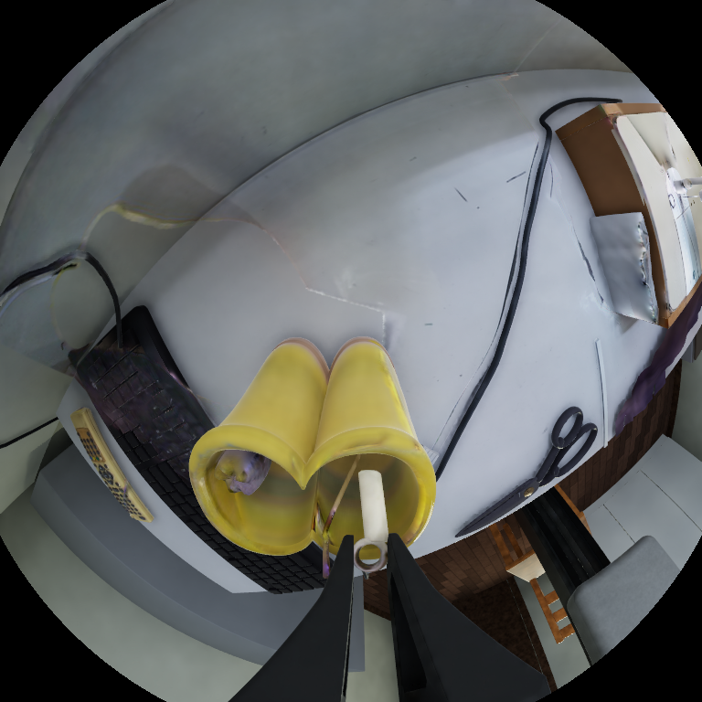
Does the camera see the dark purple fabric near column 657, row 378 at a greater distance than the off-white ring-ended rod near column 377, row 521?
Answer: Yes
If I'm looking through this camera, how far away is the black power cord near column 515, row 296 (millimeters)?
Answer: The black power cord near column 515, row 296 is at a depth of 190 mm.
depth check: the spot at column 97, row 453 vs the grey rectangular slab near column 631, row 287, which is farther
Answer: For the spot at column 97, row 453 versus the grey rectangular slab near column 631, row 287, the deeper object is the spot at column 97, row 453.
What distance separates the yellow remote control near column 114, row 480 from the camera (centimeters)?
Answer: The camera is separated from the yellow remote control near column 114, row 480 by 23.9 cm.
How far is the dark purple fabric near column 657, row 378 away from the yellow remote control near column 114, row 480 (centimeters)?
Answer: The vector from the dark purple fabric near column 657, row 378 to the yellow remote control near column 114, row 480 has a length of 76.0 cm.
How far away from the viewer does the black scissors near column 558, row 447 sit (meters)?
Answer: The black scissors near column 558, row 447 appears at a camera distance of 0.225 m.
